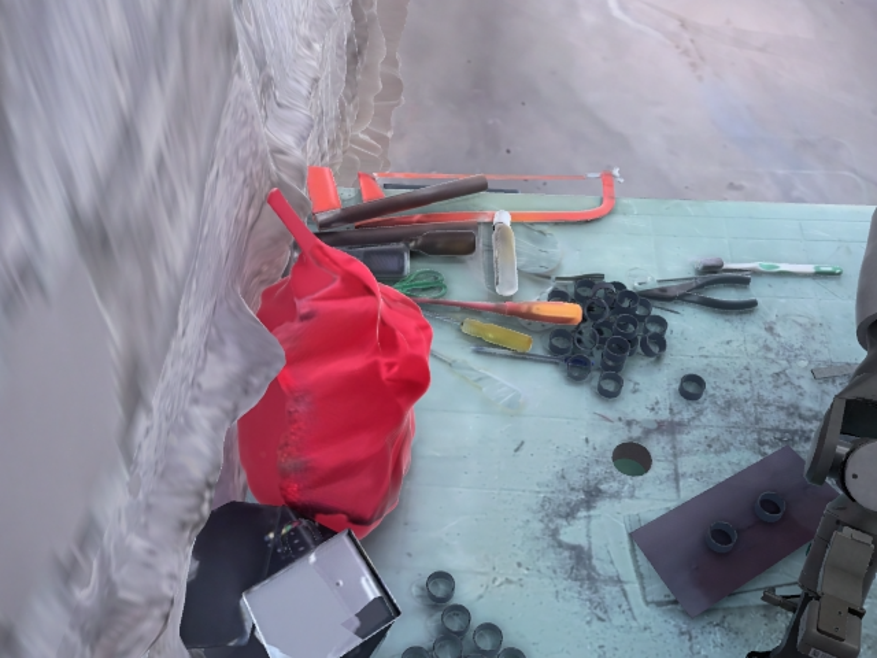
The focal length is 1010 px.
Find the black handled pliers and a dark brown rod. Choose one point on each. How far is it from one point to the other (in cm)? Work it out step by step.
Black handled pliers: at (696, 285), depth ≈ 129.9 cm
Dark brown rod: at (461, 189), depth ≈ 135.9 cm
Offset in the image plane ≈ 32.8 cm
Depth offset = 135.9 - 129.9 = 6.0 cm
Distance = √(offset in the image plane² + depth offset²) = √(32.8² + 6.0²) = 33.3 cm
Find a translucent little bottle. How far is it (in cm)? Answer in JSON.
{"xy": [509, 283], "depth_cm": 127.6}
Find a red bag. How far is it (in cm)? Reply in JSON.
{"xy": [324, 442], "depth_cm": 96.2}
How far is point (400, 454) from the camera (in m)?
1.017
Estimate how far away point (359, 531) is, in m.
1.021
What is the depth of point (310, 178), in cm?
139.9
